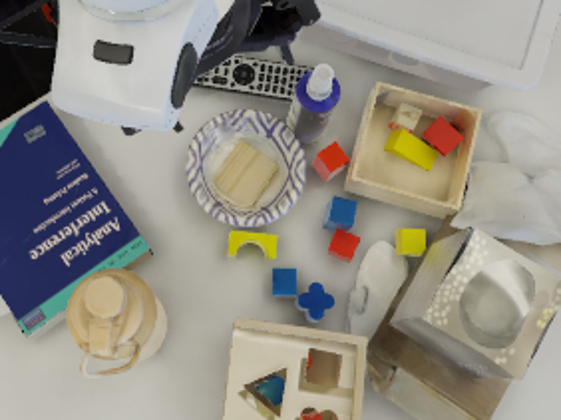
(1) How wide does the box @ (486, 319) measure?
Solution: 14.8 cm
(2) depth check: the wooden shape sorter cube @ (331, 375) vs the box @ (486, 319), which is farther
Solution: the wooden shape sorter cube
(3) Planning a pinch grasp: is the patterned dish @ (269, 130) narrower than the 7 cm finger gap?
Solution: nope
